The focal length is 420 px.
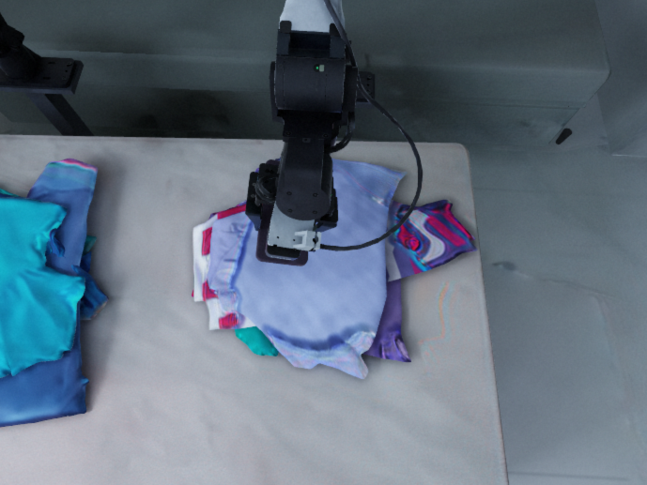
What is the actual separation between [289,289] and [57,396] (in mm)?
386

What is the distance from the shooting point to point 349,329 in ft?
2.156

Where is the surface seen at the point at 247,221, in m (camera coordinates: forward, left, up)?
(0.716, 0.131, 0.035)

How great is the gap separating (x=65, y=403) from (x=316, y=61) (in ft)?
1.992

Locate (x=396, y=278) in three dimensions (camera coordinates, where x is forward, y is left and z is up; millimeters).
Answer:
(705, -124, -61)

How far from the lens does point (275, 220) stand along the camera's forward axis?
504mm

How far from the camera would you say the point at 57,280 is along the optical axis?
662 millimetres

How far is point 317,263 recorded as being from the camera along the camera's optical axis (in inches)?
27.21

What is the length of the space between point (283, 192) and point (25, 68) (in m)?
0.754

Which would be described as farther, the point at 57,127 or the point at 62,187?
the point at 57,127

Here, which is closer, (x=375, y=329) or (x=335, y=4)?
(x=335, y=4)

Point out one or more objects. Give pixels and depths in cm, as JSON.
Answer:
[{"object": "dark blue shirt", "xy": [44, 379], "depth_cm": 62.1}]

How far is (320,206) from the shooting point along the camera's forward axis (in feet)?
1.419

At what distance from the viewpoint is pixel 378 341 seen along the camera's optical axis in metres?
0.663

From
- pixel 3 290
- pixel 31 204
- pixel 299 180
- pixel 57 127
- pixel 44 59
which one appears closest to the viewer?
pixel 299 180

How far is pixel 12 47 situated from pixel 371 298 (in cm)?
80.4

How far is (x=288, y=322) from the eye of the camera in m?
0.662

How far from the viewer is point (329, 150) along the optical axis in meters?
0.431
